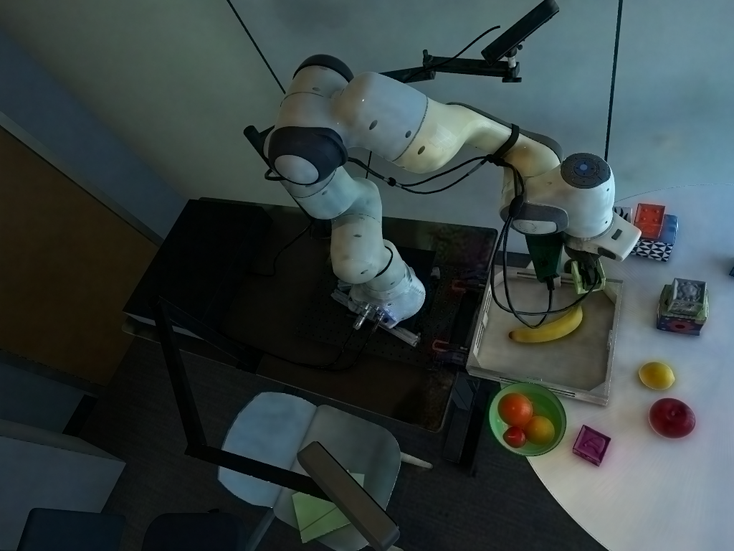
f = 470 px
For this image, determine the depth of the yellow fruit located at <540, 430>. 980 mm
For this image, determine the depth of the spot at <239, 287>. 1596 mm
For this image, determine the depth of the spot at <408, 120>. 676 mm
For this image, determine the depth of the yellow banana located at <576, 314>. 1095 mm
